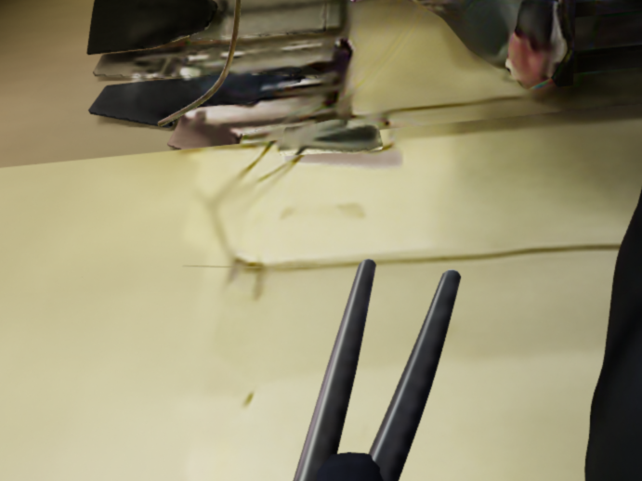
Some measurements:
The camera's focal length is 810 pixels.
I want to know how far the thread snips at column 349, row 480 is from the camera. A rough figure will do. 11 centimeters.
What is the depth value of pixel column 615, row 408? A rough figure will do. Maybe 35 centimeters.
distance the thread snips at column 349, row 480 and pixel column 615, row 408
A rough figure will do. Somewhere around 28 centimeters.
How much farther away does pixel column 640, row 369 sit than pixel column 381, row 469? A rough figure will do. Roughly 20 centimeters farther from the camera.
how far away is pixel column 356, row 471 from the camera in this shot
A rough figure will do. 11 centimeters or so.
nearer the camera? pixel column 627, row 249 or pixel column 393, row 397 Pixel column 393, row 397 is in front.
